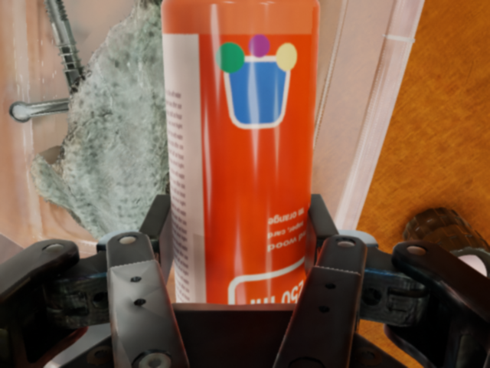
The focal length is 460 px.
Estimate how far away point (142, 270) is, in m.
0.103
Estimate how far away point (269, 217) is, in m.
0.140
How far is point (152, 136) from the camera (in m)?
0.326
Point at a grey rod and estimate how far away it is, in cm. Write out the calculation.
Position in the image: (61, 30)
Endpoints: (57, 47), (77, 41)
Apparent span = sqrt((77 - 57)^2 + (47 - 41)^2) = 21 px
Actual span: about 1.4 cm
Distance from the camera = focal length * actual span / apparent span = 460 * 1.4 / 21 = 30.7 cm
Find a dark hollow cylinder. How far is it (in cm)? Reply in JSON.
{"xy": [431, 221], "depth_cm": 40.3}
